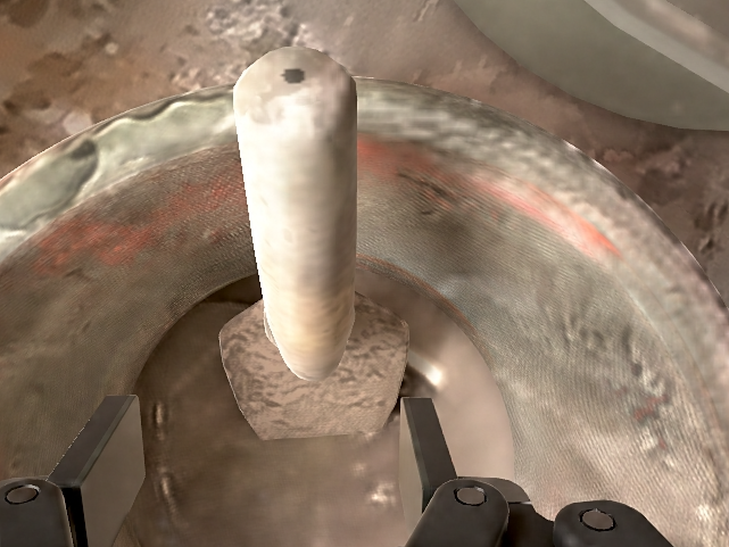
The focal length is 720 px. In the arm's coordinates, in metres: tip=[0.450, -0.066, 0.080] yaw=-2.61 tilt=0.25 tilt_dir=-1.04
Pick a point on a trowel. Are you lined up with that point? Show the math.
Trowel: pixel (356, 370)
Spot straight below the gripper: (292, 365)
Error right in the image ≈ 0.025 m
Error up in the image ≈ -0.013 m
Image right, in the arm's axes = (cos(yaw), sin(yaw)) = (cos(-2.61), sin(-2.61)) = (-0.862, -0.507)
Image up, in the arm's axes = (-sin(yaw), cos(yaw)) = (0.507, -0.862)
Move = error right · image right + error up · image up = 0.025 · (-0.862, -0.507) + (-0.013) · (0.507, -0.862) = (-0.028, -0.001) m
Target = tip + move = (0.450, -0.066) + (-0.028, -0.001) = (0.422, -0.067) m
Length of the move = √((-0.028)² + (-0.001)²) = 0.028 m
Lined up (within 0.02 m)? 0.028 ≥ 0.02, so no
